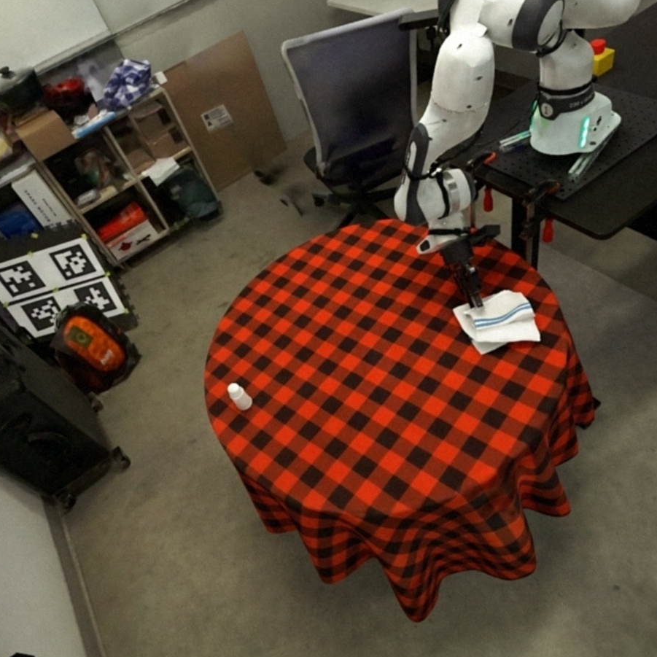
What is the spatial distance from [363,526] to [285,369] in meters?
0.435

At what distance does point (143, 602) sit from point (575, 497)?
1.480 metres

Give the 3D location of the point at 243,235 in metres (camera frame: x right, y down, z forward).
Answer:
(-0.490, -0.541, 3.000)

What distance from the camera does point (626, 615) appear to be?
58.27 inches

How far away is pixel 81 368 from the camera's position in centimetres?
234.8

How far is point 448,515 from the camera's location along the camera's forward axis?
43.63 inches

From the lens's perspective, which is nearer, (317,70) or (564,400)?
(564,400)

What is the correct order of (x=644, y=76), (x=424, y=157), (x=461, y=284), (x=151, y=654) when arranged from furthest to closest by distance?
1. (x=151, y=654)
2. (x=644, y=76)
3. (x=461, y=284)
4. (x=424, y=157)

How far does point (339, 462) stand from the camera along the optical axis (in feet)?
3.769

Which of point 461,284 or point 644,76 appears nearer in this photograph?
point 461,284

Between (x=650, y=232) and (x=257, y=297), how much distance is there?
129.9 cm

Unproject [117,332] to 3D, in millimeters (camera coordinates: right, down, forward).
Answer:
(-1029, 17, 2527)

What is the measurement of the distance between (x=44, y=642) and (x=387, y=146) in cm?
205.9

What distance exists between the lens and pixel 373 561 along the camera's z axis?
67.75 inches

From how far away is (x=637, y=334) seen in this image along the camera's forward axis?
2008mm

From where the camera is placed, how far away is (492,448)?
1.087 meters

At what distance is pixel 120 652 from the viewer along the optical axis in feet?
5.667
